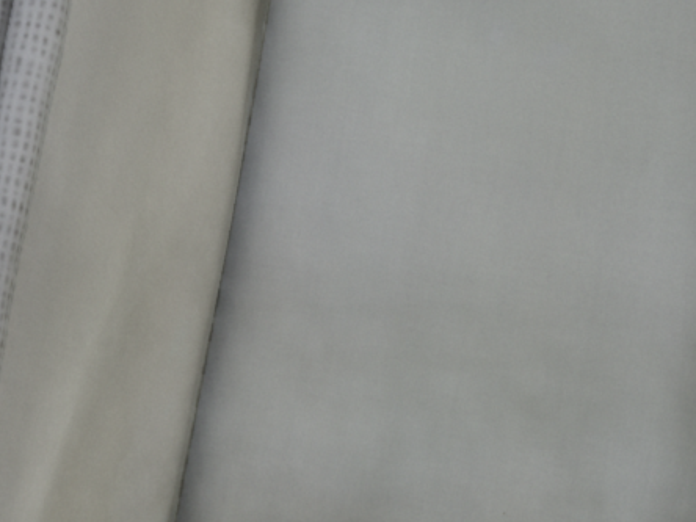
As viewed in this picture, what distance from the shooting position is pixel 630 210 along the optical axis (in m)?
0.289

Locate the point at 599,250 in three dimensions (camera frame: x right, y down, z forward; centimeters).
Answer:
(5.2, -0.2, 28.8)

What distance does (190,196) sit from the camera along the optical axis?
0.258 m

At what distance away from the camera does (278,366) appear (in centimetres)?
28.4

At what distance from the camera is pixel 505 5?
0.972ft

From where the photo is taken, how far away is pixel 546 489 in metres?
0.280

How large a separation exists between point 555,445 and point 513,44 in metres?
0.085

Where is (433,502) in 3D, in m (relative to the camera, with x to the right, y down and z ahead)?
(0.017, 0.049, 0.280)

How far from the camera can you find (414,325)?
0.285 metres

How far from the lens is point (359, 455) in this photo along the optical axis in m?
0.281

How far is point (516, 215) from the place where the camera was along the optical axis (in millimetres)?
289

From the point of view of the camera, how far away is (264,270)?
0.287 m

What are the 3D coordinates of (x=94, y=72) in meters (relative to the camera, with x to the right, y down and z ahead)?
(-0.034, -0.025, 0.184)
